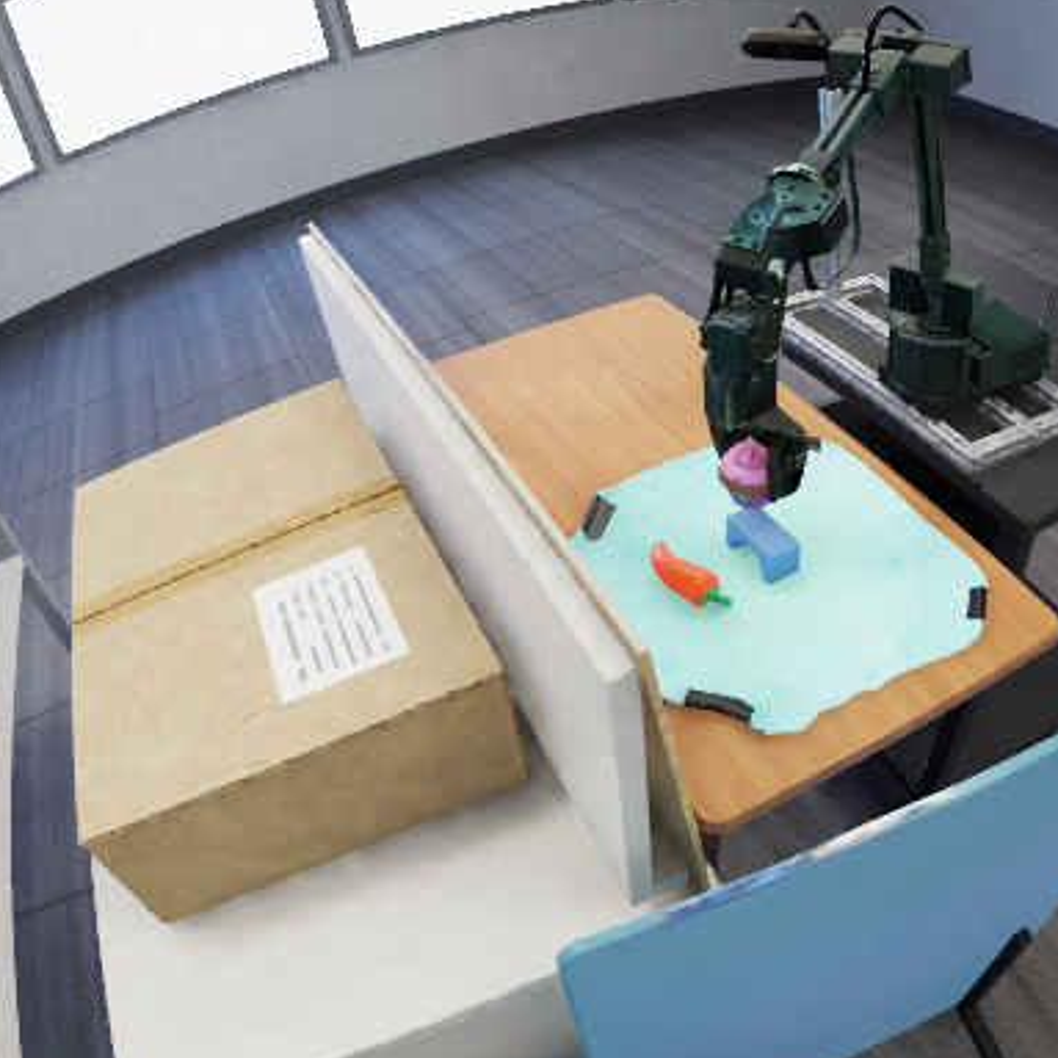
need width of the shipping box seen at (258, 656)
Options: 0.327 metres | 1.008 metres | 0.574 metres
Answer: 0.327 metres
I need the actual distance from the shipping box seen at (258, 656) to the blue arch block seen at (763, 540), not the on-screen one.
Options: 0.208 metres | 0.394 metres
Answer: 0.394 metres
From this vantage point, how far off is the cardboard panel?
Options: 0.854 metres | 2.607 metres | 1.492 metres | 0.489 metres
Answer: 0.489 metres
